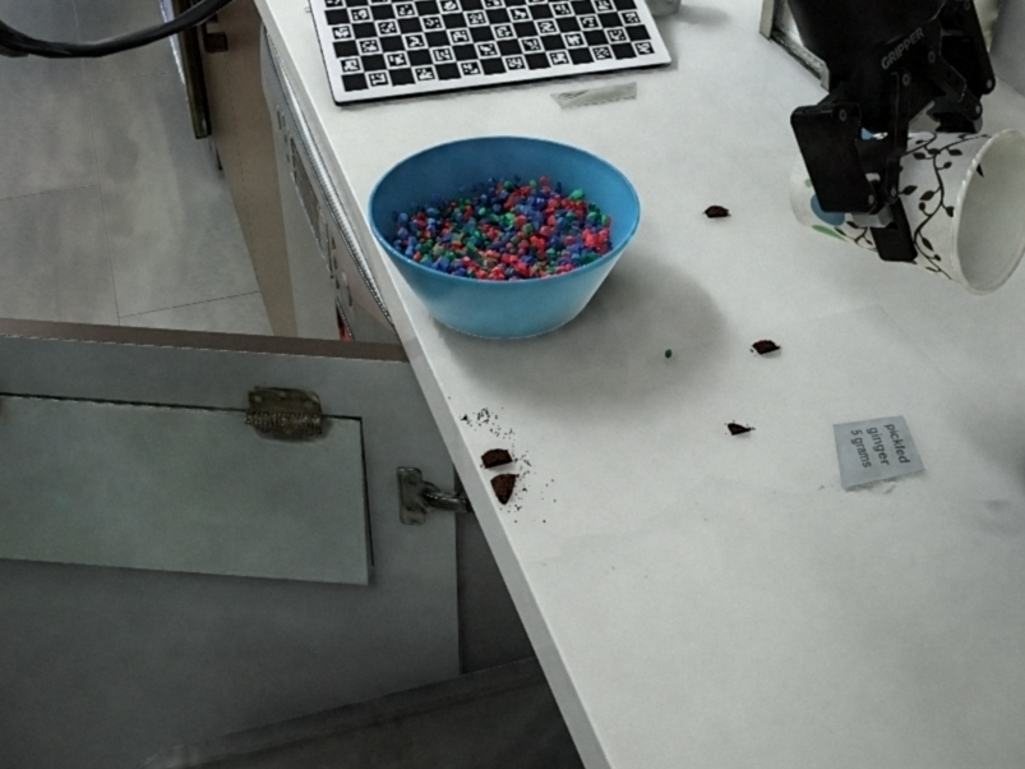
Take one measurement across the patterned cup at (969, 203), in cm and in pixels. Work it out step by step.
Real size ~ 8.2 cm
Opposite edges: (969, 134), (969, 292)
Size in pixels = 292 - 134 = 158 px
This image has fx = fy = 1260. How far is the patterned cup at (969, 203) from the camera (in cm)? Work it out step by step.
Distance from the camera = focal length * real size / size in pixels = 1260 * 8.2 / 158 = 65.4 cm
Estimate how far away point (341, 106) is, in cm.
104.8
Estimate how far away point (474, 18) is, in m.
1.122
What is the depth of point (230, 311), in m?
2.229
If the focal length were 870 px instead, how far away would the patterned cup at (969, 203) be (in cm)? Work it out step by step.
Distance from the camera = focal length * real size / size in pixels = 870 * 8.2 / 158 = 45.2 cm
